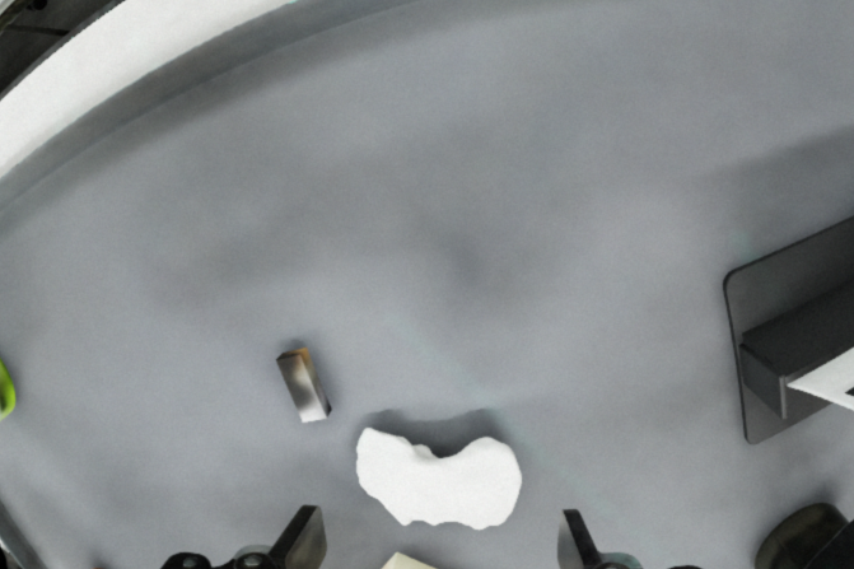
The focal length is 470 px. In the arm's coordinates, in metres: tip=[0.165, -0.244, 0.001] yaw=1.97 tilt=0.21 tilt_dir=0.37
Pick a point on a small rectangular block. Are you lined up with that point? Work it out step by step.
Small rectangular block: pixel (297, 371)
Spot straight below the gripper: (444, 473)
Offset right in the picture ~ -0.063 m
Offset up in the picture ~ 0.043 m
Picture right, in the arm's axes = (cos(yaw), sin(yaw)) = (cos(1.97), sin(1.97)) = (-0.389, 0.921)
Picture up, in the arm's axes = (-sin(yaw), cos(yaw)) = (-0.921, -0.389)
Move = offset right * picture right + offset up * picture up = -0.063 * (-0.389, 0.921) + 0.043 * (-0.921, -0.389) = (-0.015, -0.075) m
Target = tip + move = (0.165, -0.244) + (-0.015, -0.075) = (0.150, -0.319) m
Distance to move = sqrt((-0.015)**2 + (-0.075)**2) = 0.076 m
Lined up (within 0.02 m)? 0.076 >= 0.02, so no
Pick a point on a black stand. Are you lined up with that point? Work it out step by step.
Black stand: pixel (785, 309)
Spot straight below the gripper: (444, 473)
Offset right in the picture ~ 0.161 m
Offset up in the picture ~ 0.068 m
Picture right, in the arm's axes = (cos(yaw), sin(yaw)) = (cos(1.97), sin(1.97)) = (-0.389, 0.921)
Picture up, in the arm's axes = (-sin(yaw), cos(yaw)) = (-0.921, -0.389)
Move = offset right * picture right + offset up * picture up = 0.161 * (-0.389, 0.921) + 0.068 * (-0.921, -0.389) = (-0.125, 0.122) m
Target = tip + move = (0.165, -0.244) + (-0.125, 0.122) = (0.040, -0.122) m
Distance to move = sqrt((-0.125)**2 + 0.122**2) = 0.175 m
Lined up (within 0.02 m)? 0.175 >= 0.02, so no
